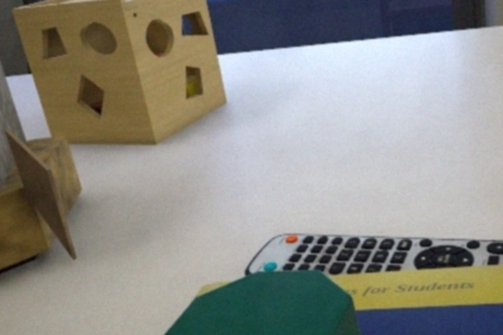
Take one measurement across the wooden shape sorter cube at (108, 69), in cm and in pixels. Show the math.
True size ≈ 18.9 cm
Edges: (35, 85), (215, 47)
Size in the image = √((215 − 35)² + (85 − 47)²) = 184 px
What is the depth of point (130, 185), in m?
0.585
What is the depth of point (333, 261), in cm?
36.7
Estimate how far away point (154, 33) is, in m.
0.781
